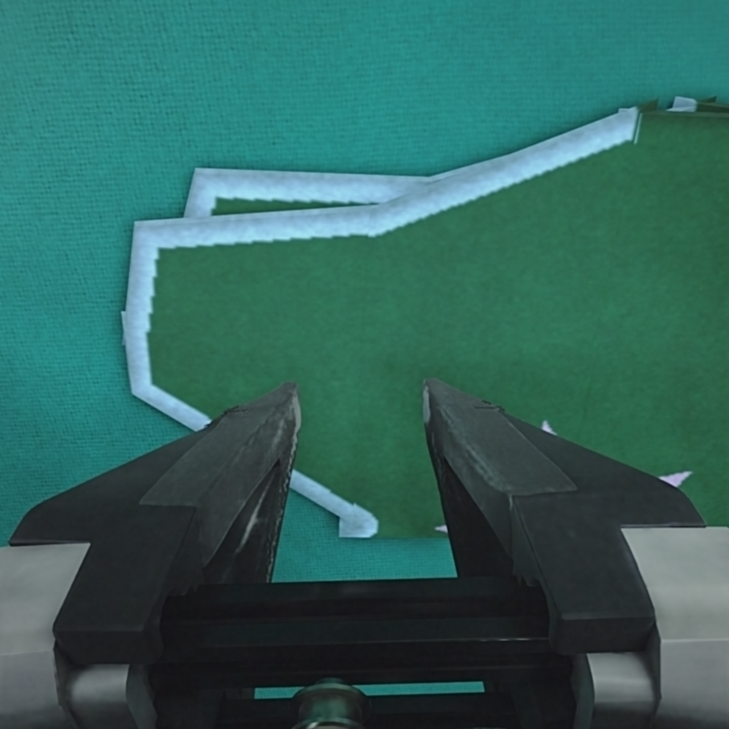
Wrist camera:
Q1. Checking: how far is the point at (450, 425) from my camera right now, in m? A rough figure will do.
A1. It's about 0.13 metres away.

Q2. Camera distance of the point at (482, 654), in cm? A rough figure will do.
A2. The point at (482, 654) sits about 9 centimetres away.

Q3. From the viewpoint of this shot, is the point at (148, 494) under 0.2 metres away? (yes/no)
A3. yes

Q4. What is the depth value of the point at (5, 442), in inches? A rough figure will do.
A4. Approximately 8 inches.

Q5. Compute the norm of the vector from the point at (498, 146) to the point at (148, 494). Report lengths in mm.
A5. About 146 millimetres.

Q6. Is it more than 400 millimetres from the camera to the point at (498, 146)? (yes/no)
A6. no

